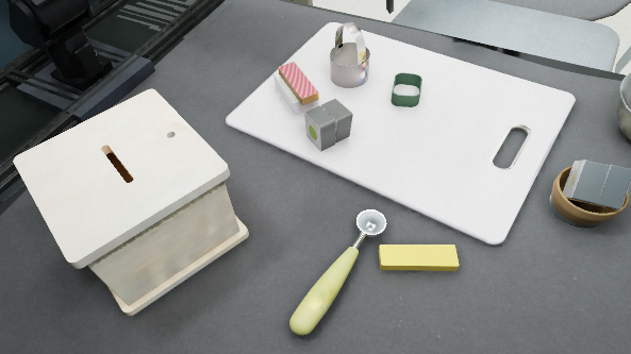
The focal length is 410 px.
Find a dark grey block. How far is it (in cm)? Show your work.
Position in the image: (608, 197)
Opposite edges: (606, 207), (621, 167)
Apparent size = sqrt((621 - 606)^2 + (207 - 167)^2) = 43 px
Actual size ≈ 3.9 cm
Distance = focal length * actual size / apparent size = 410 * 3.9 / 43 = 37.2 cm
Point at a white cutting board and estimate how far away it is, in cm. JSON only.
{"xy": [414, 166], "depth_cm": 47.9}
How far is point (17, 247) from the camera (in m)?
0.464
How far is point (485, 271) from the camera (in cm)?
40.6
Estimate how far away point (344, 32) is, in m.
0.639
